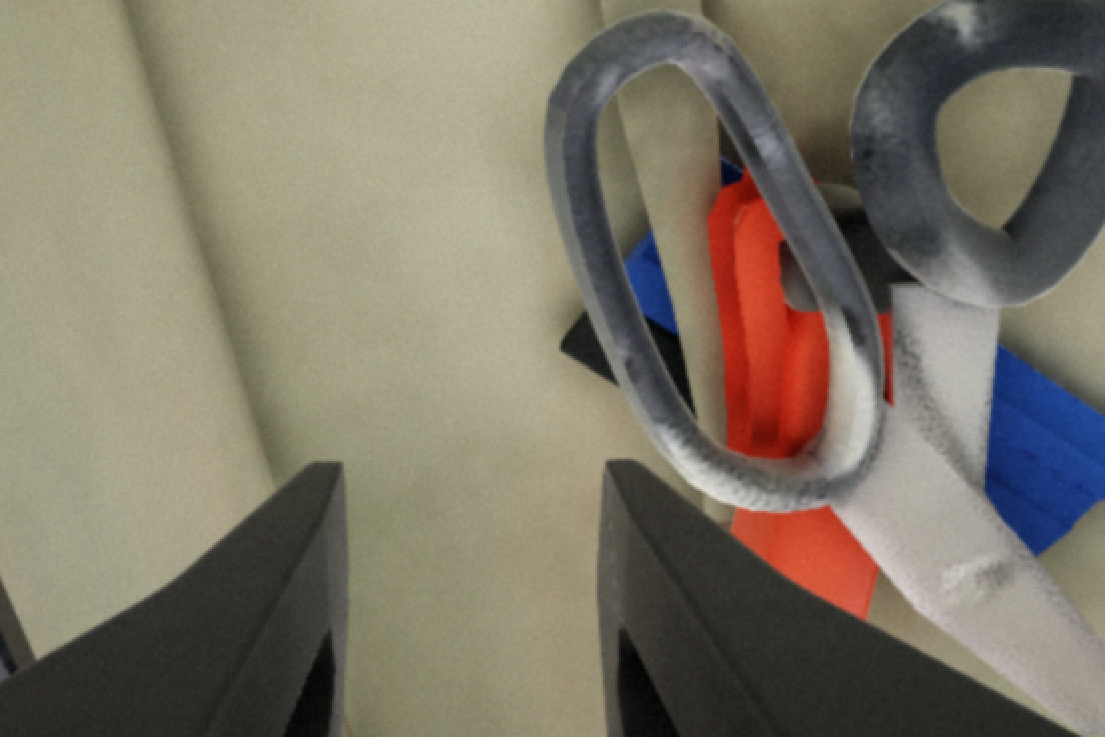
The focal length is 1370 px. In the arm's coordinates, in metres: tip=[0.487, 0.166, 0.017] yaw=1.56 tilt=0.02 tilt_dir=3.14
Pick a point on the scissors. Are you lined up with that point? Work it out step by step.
Scissors: at (905, 447)
Going straight down, the gripper lands at: (465, 105)
Offset right in the image ≈ 0.068 m
Offset up in the image ≈ -0.045 m
Image right, in the arm's axes = (cos(yaw), sin(yaw)) = (cos(1.56), sin(1.56)) = (0.011, 1.000)
Image up, in the arm's axes = (-sin(yaw), cos(yaw)) = (-1.000, 0.011)
Move = offset right × image right + offset up × image up = 0.068 × (0.011, 1.000) + (-0.045) × (-1.000, 0.011) = (0.046, 0.068) m
Target = tip + move = (0.487, 0.166) + (0.046, 0.068) = (0.533, 0.234) m
Length of the move = √(0.046² + 0.068²) = 0.082 m
Lined up (within 0.02 m)? 0.082 ≥ 0.02, so no
